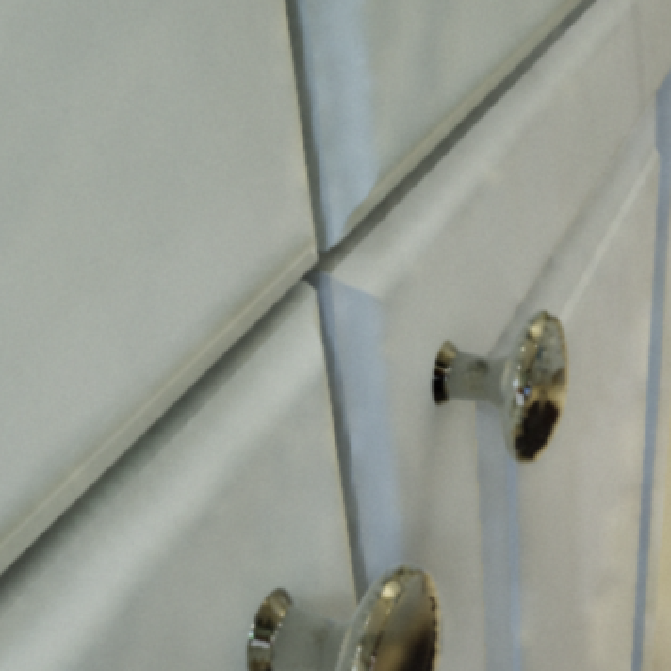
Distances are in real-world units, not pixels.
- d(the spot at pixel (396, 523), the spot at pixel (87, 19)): 13 cm
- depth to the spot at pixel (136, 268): 11 cm
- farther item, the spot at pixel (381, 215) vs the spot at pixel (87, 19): The spot at pixel (381, 215)
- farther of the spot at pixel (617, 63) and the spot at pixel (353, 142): The spot at pixel (617, 63)
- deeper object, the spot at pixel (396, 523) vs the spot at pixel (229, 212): The spot at pixel (396, 523)
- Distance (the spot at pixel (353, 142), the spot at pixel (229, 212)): 4 cm
